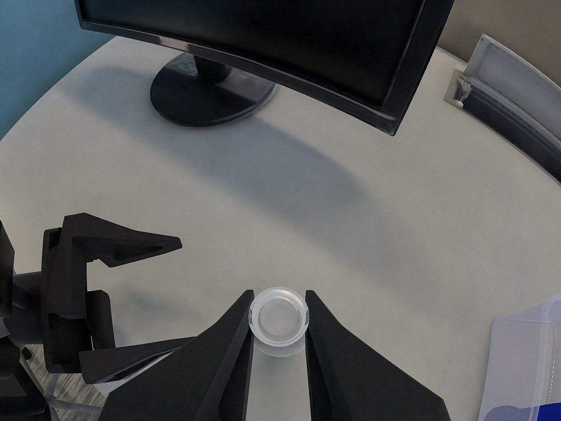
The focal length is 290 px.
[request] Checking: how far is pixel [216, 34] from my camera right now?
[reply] 270 millimetres
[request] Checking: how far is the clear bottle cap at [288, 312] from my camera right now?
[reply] 94 millimetres
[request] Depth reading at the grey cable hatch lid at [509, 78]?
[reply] 391 millimetres
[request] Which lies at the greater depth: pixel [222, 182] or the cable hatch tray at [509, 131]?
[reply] the cable hatch tray at [509, 131]
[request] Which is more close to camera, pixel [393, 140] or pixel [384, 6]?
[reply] pixel [384, 6]
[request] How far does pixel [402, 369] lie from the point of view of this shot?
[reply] 241 millimetres
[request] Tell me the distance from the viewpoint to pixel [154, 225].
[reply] 308 millimetres
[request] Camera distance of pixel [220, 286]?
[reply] 279 millimetres
